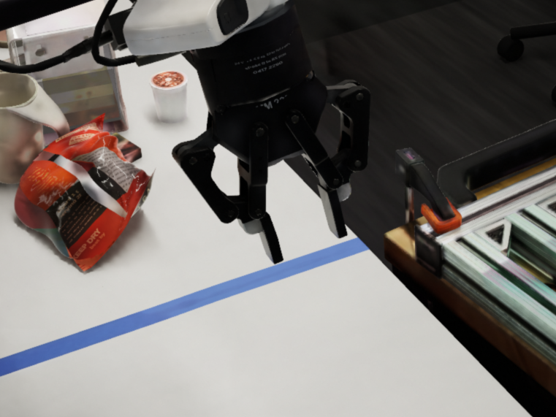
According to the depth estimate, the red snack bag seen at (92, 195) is 1.24 m from the camera.
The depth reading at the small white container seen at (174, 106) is 1.44 m.
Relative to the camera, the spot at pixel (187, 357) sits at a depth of 1.12 m.
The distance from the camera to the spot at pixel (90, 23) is 1.37 m.
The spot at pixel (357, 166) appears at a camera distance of 0.86 m.
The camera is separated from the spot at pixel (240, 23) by 0.75 m.
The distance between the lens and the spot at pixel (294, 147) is 0.85 m.
